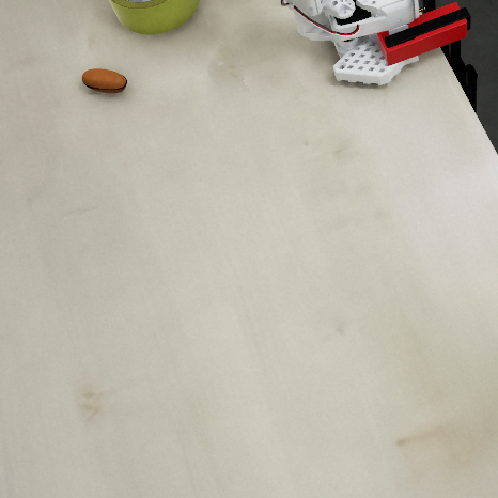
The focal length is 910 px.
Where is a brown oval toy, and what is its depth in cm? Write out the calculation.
Pixel: (112, 82)
Endpoints: (82, 80), (126, 80)
Size in the image = 126 − 82 = 44 px
Real size ≈ 4.9 cm
Depth = focal length × real size ÷ size in the image = 910 × 4.9 ÷ 44 = 101.3 cm
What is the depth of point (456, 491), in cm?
77.2
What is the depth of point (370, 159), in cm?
91.7
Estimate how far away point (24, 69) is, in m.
1.014
